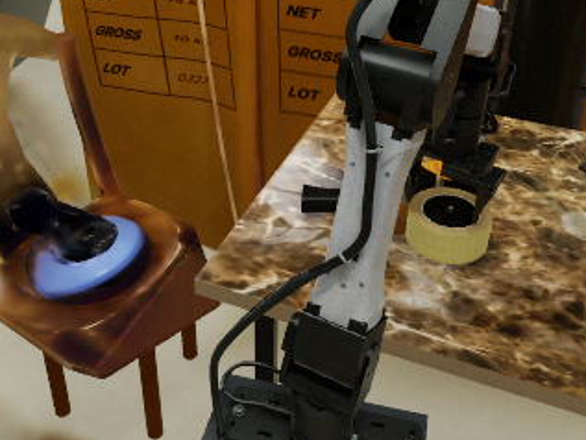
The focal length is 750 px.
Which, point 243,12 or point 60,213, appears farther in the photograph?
point 243,12

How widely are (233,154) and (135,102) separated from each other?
29.3 centimetres

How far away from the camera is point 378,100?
2.148ft

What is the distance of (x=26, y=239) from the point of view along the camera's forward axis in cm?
158.8

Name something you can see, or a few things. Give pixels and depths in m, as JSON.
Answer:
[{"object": "pale yellow tape roll", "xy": [474, 241], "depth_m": 1.003}]

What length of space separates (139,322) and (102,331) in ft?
0.224

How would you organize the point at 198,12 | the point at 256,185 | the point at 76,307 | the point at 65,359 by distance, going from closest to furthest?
1. the point at 65,359
2. the point at 76,307
3. the point at 198,12
4. the point at 256,185

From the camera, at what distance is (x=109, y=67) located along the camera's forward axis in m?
1.892

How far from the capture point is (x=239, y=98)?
180.7 centimetres

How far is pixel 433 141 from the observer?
37.59 inches

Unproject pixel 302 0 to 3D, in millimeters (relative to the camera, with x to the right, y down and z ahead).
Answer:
(20, -479, 1616)

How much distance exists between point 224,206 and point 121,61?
0.461 metres

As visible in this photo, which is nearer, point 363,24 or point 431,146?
point 363,24

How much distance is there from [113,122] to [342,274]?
142.2 centimetres

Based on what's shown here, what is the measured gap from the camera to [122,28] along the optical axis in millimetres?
1807

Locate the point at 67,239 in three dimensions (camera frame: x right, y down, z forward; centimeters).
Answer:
(-44.0, 3.8, 145.8)

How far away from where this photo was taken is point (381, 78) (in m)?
0.644

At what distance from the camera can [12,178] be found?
1.612 m
